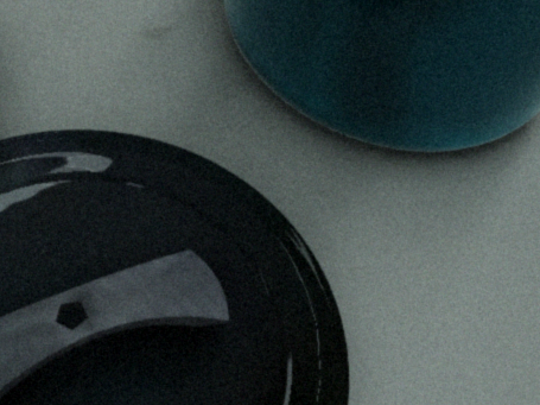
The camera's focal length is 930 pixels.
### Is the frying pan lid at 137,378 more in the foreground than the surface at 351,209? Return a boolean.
true

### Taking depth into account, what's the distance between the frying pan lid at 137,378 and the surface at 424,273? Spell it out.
ninety-four millimetres

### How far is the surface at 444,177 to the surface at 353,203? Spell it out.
thirty-one millimetres

